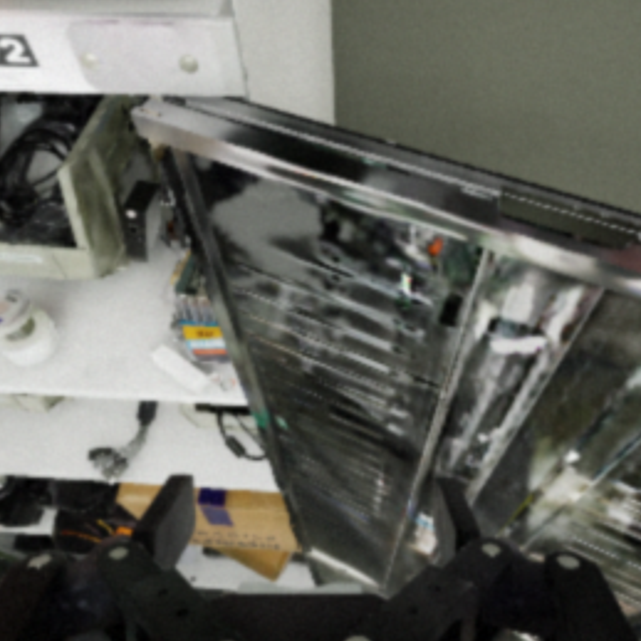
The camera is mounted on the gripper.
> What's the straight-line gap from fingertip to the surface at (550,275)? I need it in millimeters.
121 millimeters.
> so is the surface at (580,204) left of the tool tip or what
No.
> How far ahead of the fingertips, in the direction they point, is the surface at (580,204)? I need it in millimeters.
20 millimeters.
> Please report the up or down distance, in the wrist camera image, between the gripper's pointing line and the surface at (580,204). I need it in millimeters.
Up by 101 millimeters.
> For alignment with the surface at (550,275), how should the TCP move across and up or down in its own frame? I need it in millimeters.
Right by 92 millimeters; up by 74 millimeters.
